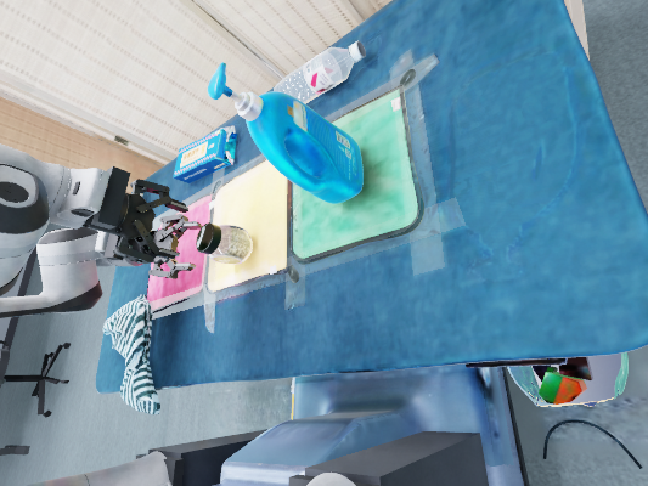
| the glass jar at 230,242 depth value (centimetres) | 75 |
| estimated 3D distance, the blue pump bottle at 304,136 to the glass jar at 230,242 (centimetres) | 31 |
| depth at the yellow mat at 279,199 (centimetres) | 79 |
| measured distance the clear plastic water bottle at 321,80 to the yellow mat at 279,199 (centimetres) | 26 |
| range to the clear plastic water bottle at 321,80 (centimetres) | 73 |
